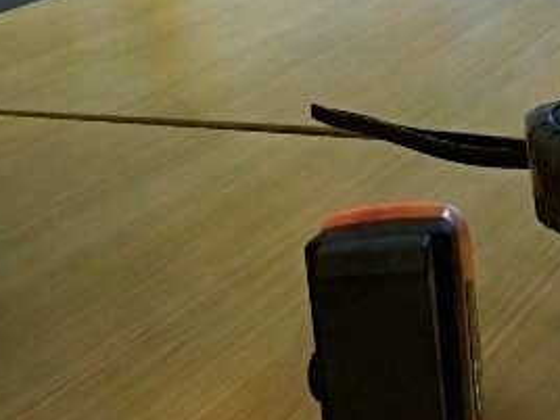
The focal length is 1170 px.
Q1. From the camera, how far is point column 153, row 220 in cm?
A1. 58.3 centimeters

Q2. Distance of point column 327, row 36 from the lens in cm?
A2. 91.3 centimeters

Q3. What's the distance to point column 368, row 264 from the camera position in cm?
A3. 29.1 centimeters

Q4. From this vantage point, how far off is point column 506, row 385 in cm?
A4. 38.3 centimeters

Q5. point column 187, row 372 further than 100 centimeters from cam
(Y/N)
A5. N

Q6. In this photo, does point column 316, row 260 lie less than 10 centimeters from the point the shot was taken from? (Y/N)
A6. N

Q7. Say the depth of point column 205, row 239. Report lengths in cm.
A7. 54.8 centimeters

